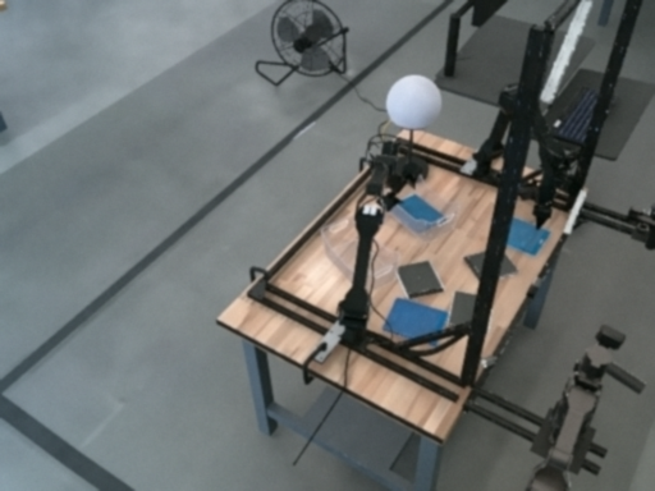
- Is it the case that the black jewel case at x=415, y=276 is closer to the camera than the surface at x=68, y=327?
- Yes
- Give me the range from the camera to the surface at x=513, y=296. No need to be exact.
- 208 cm
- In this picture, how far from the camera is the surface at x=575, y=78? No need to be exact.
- 307 cm
